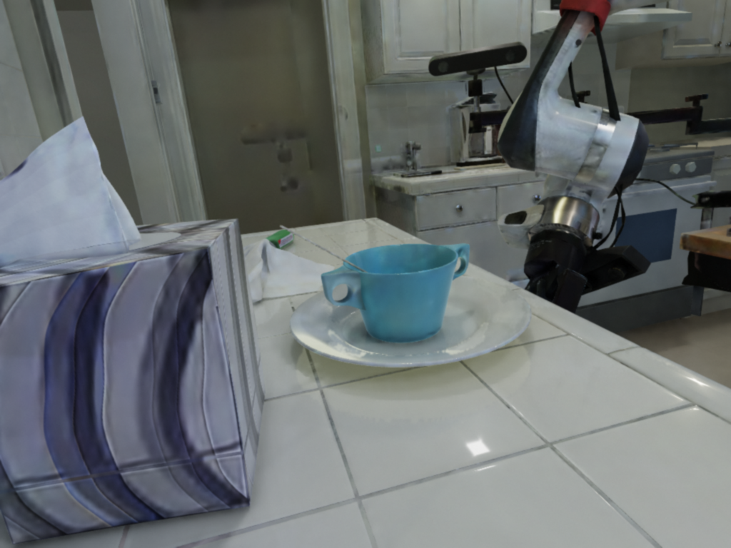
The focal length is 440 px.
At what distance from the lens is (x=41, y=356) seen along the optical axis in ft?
0.632

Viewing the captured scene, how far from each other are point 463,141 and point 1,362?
2304 mm

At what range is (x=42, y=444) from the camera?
201 millimetres

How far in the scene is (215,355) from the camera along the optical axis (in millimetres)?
205

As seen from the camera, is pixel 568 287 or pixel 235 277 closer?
pixel 235 277

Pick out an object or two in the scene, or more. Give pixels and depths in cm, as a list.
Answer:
- light blue cup (398,308): 34.9 cm
- protruding tissue (49,211): 22.5 cm

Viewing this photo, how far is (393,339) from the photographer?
36.6 centimetres

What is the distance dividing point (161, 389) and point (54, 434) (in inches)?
2.00

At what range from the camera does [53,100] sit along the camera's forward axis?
89.7cm

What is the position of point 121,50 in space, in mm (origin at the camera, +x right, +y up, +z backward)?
(-886, 814, -1610)

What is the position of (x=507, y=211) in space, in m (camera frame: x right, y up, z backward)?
(0.638, 0.281, -1.994)

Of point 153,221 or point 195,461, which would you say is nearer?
point 195,461

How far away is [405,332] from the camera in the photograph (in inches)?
14.19

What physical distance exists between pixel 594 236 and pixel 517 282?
1557 mm

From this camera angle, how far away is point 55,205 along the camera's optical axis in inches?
8.85

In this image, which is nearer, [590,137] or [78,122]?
[78,122]

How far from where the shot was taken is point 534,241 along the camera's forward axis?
62.7 cm

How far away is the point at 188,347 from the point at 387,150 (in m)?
2.305
